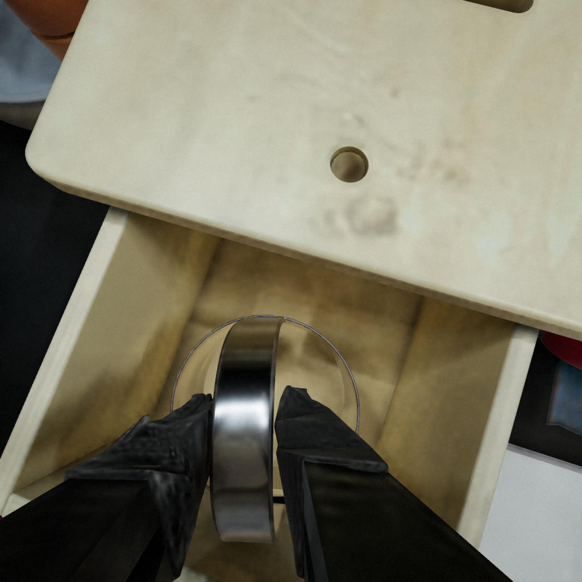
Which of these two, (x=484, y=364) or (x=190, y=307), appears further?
(x=190, y=307)

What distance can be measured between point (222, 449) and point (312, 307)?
4.37 inches

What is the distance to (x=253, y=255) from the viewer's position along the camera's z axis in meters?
0.18

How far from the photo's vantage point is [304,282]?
17.7 cm

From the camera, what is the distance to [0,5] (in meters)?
0.20

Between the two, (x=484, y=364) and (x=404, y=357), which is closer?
(x=484, y=364)

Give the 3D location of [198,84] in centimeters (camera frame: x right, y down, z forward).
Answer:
(-2.2, -4.8, 8.6)

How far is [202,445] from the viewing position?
0.07 m

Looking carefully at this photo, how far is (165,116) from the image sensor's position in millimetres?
85

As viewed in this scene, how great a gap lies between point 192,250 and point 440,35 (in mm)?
107

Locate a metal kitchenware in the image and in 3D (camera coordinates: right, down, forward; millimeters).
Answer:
(249,418), at (-8, 24, 69)

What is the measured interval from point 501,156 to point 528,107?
0.01 m

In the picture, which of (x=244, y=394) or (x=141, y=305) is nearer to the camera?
(x=244, y=394)

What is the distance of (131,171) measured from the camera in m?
0.08

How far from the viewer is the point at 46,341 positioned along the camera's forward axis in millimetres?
187

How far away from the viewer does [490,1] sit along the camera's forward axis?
0.311 feet

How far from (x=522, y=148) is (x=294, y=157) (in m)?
0.05

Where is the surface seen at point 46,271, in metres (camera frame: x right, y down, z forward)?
(-0.128, -0.010, 0.192)
